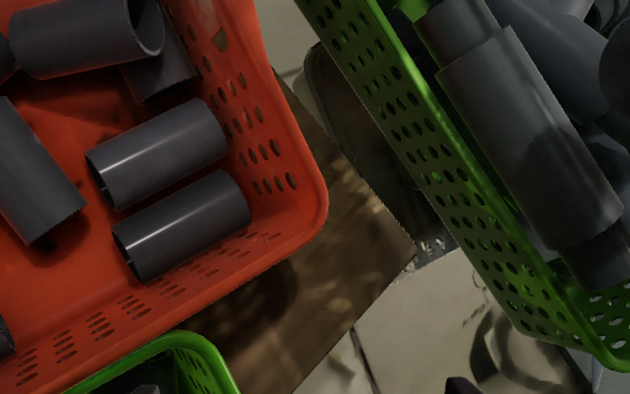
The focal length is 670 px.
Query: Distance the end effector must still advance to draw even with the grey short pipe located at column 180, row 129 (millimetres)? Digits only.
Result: 201
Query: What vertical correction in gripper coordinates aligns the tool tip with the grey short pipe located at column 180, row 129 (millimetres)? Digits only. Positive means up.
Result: -30
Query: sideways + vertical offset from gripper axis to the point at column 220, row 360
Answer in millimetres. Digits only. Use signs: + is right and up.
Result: [-29, -84]
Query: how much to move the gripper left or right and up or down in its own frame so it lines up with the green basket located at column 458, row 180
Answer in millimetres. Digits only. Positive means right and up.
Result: [80, -66]
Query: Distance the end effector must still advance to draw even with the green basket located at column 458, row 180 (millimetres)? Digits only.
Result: 219
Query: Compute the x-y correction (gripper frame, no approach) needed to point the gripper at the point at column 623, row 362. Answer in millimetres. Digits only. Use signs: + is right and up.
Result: [156, -139]
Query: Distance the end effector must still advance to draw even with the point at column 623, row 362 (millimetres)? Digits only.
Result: 167
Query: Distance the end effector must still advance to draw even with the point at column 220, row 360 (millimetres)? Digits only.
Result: 110
